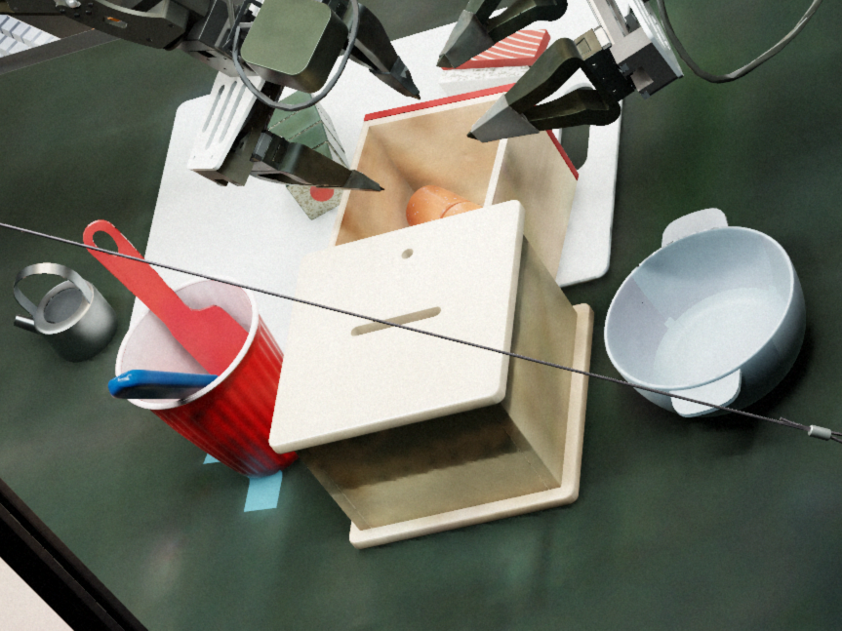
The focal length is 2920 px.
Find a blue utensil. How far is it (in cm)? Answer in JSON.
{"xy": [135, 381], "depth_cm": 170.0}
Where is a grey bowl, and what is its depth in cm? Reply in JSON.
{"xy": [750, 329], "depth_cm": 173.0}
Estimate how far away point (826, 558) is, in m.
1.599
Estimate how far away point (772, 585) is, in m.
1.604
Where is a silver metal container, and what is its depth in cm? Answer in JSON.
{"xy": [87, 334], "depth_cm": 198.2}
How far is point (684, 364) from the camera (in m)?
1.734
